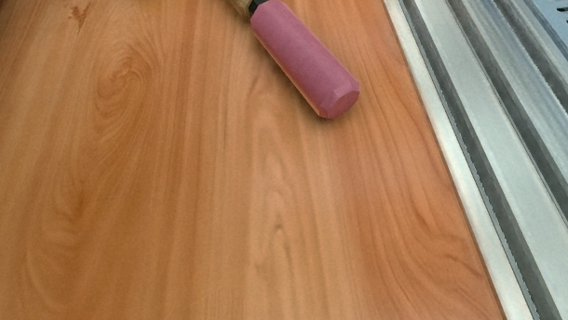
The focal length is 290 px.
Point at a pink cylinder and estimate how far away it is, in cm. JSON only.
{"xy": [325, 75], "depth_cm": 14.0}
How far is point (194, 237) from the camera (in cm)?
12.9
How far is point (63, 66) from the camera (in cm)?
17.9
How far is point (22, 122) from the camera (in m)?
0.160
